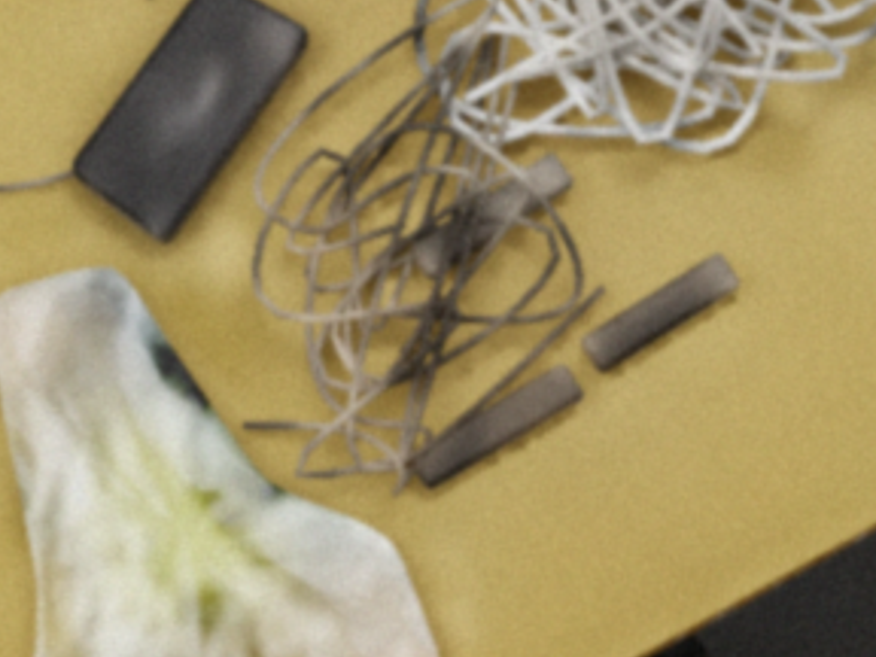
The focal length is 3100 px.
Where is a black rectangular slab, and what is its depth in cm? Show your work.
Pixel: (165, 171)
Endpoints: (115, 210), (264, 3)
Size in the image = √((264 − 115)² + (210 − 3)²) = 255 px
Real size ≈ 9.0 cm
Distance from the camera = focal length × real size ÷ size in the image = 3100 × 9.0 ÷ 255 = 109.4 cm
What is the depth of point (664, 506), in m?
1.041
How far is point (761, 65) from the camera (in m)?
1.092
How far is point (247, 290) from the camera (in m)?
1.074
